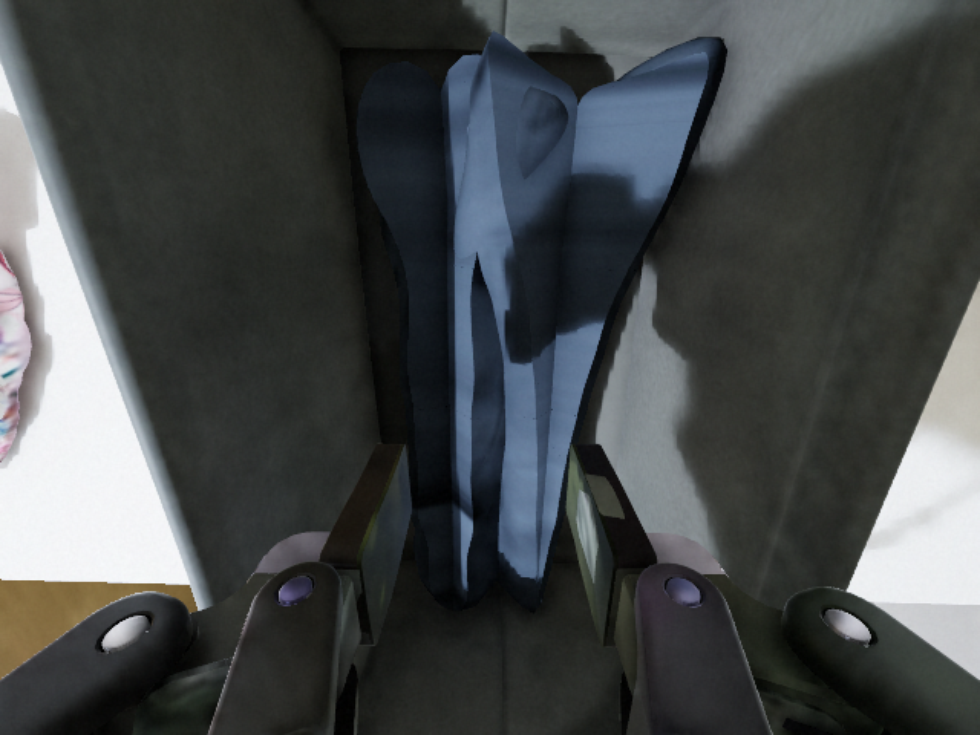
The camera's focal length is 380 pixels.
the spot at pixel (293, 16) approach depth from the jaw tips: 6 cm
the spot at pixel (627, 438) approach depth from the jaw tips: 9 cm
the spot at pixel (345, 467) approach depth from the jaw tips: 6 cm
planar end effector move to the spot at pixel (293, 16): Left by 6 cm; up by 12 cm
lateral correction for the spot at pixel (345, 467): Left
hand lateral shift for the spot at pixel (627, 438): Right by 7 cm
